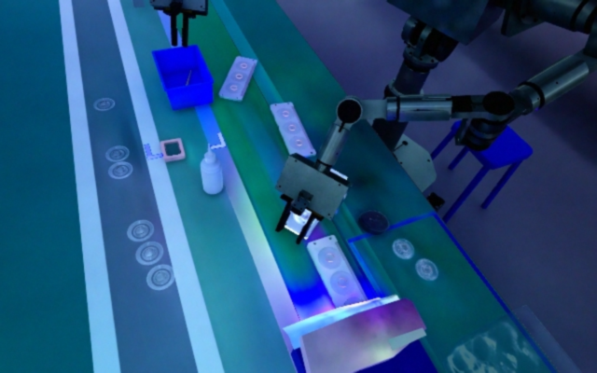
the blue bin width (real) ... 14.3 cm.
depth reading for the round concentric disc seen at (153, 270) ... 70.6 cm.
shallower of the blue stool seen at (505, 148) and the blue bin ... The blue bin.
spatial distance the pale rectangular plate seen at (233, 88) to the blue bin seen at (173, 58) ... 20.2 cm.
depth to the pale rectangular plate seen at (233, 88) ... 108.8 cm.
